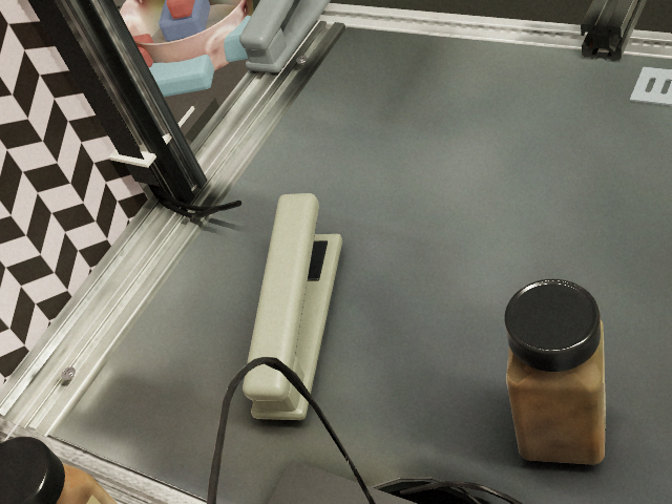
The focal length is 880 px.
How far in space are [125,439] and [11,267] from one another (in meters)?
0.14

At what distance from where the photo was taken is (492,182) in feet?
2.04

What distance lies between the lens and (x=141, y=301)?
62.1 cm

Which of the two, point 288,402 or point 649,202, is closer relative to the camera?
point 288,402

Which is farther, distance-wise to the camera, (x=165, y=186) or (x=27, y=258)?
(x=165, y=186)

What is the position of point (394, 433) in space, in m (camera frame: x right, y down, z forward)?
(0.034, 0.105, 0.510)

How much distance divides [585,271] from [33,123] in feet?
1.22

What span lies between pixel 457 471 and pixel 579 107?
0.30 meters

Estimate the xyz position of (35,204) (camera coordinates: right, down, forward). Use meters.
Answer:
(-0.204, -0.032, 0.597)

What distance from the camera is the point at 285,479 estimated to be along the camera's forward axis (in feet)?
1.64

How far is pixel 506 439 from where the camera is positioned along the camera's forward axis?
1.610 feet

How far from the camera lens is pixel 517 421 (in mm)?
442

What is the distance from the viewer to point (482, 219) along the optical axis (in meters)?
0.60

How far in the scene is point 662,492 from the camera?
45.1 cm

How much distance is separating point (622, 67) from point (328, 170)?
0.24 metres

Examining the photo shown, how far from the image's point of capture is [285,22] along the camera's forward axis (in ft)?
2.51

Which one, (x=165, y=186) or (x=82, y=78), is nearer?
(x=82, y=78)
